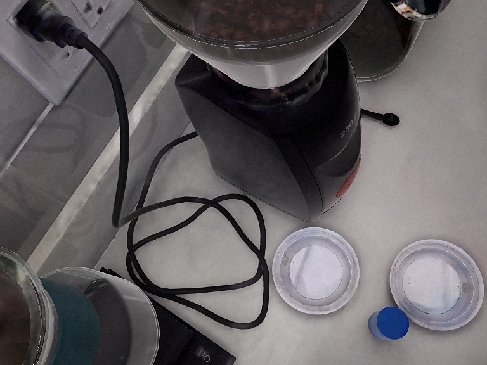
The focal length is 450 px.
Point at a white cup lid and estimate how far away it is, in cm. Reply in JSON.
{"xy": [323, 255], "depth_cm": 50.7}
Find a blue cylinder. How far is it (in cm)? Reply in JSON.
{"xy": [395, 329], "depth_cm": 42.0}
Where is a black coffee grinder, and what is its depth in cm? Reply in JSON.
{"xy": [262, 105], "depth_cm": 32.7}
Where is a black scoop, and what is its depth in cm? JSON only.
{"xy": [391, 120], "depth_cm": 54.9}
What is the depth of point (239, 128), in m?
0.350
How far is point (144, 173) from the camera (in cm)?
53.8
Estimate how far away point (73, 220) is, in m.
0.451
